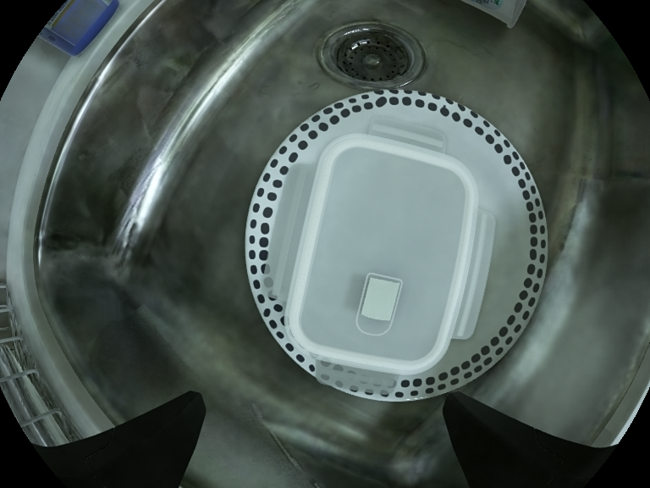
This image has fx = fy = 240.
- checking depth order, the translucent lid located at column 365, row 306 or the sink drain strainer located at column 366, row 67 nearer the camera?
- Should be the translucent lid.
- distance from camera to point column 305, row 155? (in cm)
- It's about 18.8 cm away.
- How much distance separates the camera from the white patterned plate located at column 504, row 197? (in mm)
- It's roughly 169 mm from the lens.
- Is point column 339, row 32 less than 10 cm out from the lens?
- No.
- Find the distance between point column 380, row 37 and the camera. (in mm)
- The camera is 208 mm from point column 380, row 37.
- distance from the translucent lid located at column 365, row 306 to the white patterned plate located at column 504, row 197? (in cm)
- 15.2 cm or so.
